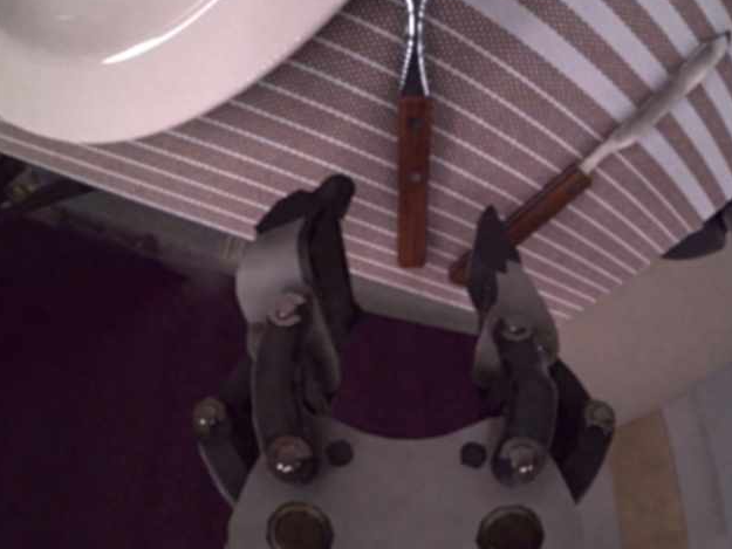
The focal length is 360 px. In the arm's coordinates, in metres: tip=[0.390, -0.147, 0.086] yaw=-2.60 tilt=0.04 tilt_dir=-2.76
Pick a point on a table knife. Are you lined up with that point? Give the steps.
Table knife: at (538, 208)
Going straight down, the gripper lands at: (411, 172)
Gap right in the picture ≈ 0.061 m
Gap up in the picture ≈ -0.021 m
Picture right, in the arm's axes = (cos(yaw), sin(yaw)) = (cos(-2.60), sin(-2.60)) = (-0.857, -0.516)
Picture up, in the arm's axes = (-sin(yaw), cos(yaw)) = (0.516, -0.857)
Move = gap right · picture right + gap up · picture up = 0.061 · (-0.857, -0.516) + (-0.021) · (0.516, -0.857) = (-0.063, -0.013) m
Goal = tip + move = (0.390, -0.147) + (-0.063, -0.013) = (0.327, -0.160) m
Distance to move = √((-0.063)² + (-0.013)²) = 0.064 m
Lined up (within 0.02 m)? 0.064 ≥ 0.02, so no
